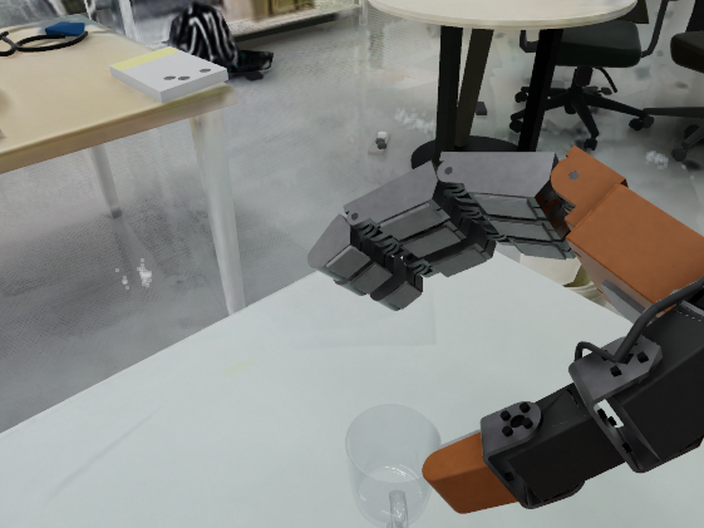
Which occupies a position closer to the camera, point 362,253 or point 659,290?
point 659,290

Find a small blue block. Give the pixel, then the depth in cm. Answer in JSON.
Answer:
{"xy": [63, 28], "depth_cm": 176.6}

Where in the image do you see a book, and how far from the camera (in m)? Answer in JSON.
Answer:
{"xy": [154, 80], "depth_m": 1.371}

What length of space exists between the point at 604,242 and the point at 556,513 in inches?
13.50

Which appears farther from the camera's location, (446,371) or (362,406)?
(446,371)

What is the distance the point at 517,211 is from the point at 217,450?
39.6cm

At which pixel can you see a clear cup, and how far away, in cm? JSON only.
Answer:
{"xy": [395, 464], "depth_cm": 54.9}

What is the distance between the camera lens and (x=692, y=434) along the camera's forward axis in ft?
0.704

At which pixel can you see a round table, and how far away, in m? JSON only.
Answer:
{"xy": [482, 15], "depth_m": 1.974}

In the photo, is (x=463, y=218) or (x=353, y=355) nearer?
(x=463, y=218)

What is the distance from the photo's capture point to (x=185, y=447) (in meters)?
0.579

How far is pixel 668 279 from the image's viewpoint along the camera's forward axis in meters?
0.259

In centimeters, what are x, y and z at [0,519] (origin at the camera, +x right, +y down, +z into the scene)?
(-31.5, 22.9, 51.6)

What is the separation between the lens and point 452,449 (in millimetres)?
249

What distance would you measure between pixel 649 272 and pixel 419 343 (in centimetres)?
44.6

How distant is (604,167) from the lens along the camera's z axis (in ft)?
0.972

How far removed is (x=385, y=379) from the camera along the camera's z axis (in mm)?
651

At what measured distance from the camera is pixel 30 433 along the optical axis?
23.31 inches

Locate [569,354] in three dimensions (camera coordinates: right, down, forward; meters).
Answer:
(0.251, 0.105, 0.682)

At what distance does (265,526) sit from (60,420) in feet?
0.838

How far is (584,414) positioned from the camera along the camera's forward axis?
0.712 ft
